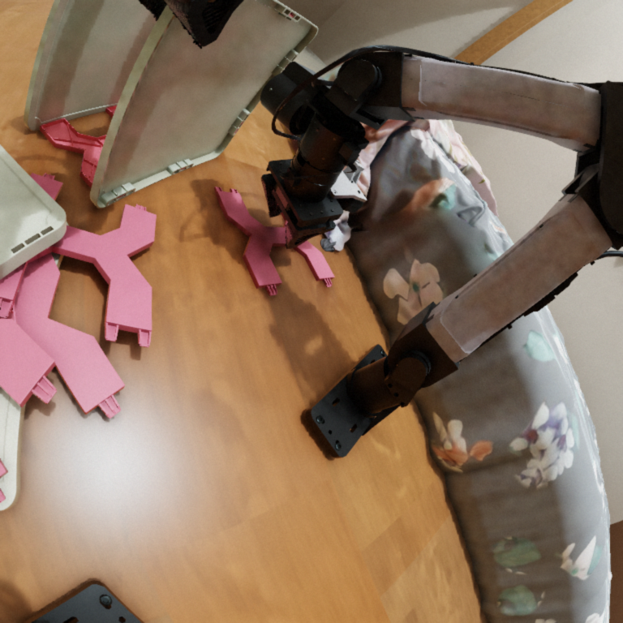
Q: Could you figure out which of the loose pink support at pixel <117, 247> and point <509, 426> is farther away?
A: Point <509, 426>
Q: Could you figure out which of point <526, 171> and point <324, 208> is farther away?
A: Point <526, 171>
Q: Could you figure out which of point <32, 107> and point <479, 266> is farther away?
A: Point <479, 266>
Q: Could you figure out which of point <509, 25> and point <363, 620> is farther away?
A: Point <509, 25>
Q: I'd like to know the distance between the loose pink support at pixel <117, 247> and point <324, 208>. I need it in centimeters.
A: 24.0 cm
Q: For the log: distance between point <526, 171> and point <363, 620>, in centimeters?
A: 188.4 cm
